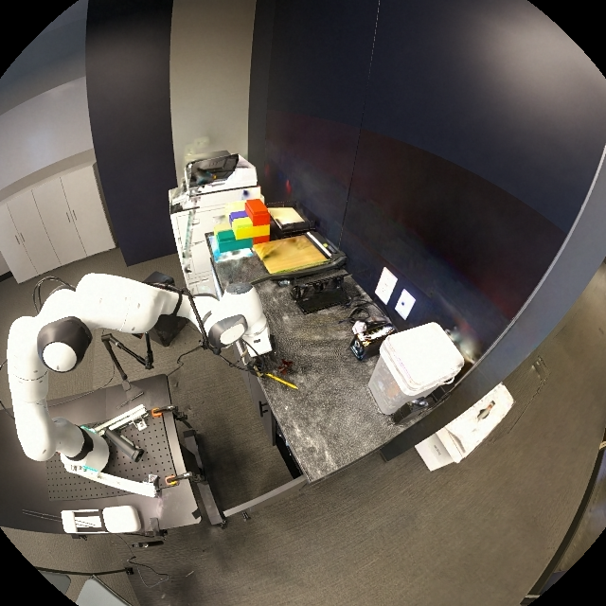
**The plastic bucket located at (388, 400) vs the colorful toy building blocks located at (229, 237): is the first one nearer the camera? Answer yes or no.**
Yes.

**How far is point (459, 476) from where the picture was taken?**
Approximately 1.30 m.

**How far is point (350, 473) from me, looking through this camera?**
Approximately 1.35 m.

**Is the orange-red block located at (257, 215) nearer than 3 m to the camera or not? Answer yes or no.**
Yes.

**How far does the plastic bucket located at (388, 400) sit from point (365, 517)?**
Approximately 1.05 m.

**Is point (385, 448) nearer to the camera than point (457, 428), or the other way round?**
Point (457, 428).

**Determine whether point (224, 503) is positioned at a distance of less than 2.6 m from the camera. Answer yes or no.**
Yes.

